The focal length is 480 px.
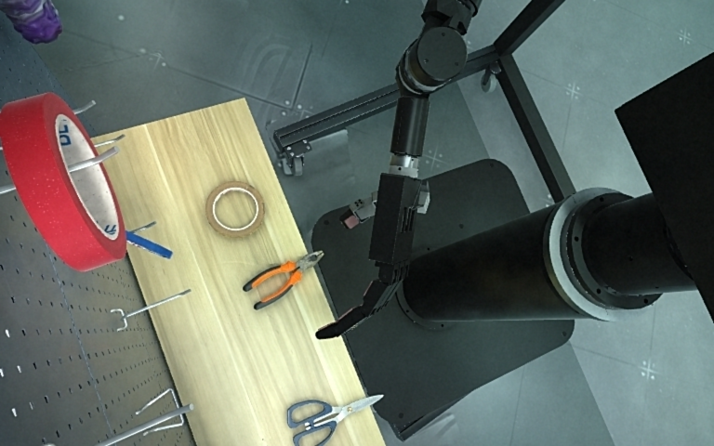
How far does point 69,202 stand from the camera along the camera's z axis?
0.831 ft

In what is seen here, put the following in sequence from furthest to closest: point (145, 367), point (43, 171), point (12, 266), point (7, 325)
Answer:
point (145, 367), point (12, 266), point (7, 325), point (43, 171)

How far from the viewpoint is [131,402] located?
1.763 feet

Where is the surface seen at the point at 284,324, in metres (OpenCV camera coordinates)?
(-0.134, 0.188, 0.878)

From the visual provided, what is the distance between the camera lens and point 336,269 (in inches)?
44.84

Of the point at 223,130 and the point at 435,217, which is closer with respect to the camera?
the point at 223,130

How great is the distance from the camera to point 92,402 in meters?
0.418

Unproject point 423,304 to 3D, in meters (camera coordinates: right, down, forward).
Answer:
(0.148, 0.181, 1.059)

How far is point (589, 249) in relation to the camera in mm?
576

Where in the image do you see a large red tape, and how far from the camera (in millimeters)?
(33,156), 247 millimeters

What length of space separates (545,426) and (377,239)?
1284mm

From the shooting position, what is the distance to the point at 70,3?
5.030 feet

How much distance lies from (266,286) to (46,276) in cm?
48.0

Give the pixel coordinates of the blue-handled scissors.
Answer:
(310, 429)

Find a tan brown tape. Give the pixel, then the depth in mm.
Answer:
[210,216], 876 mm

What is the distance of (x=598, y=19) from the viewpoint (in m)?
2.043

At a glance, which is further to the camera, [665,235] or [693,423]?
[693,423]

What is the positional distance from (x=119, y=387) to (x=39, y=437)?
0.221 meters

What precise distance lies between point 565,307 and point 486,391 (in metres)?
1.079

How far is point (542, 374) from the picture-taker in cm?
165.2
